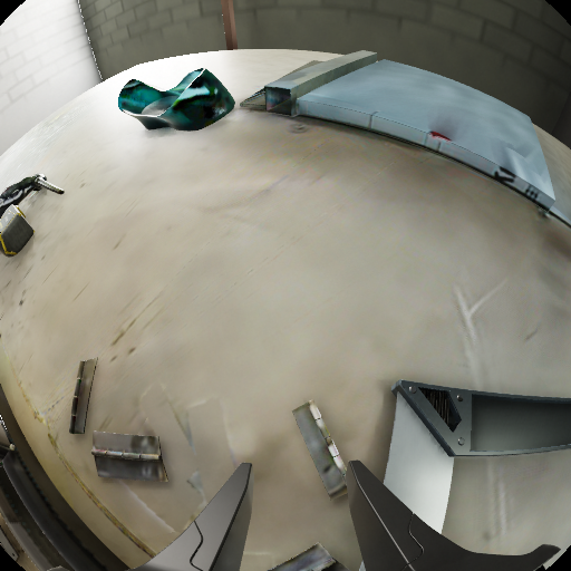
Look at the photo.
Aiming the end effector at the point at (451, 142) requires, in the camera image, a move up.
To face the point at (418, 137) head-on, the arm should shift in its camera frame up.
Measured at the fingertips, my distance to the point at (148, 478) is ten centimetres.
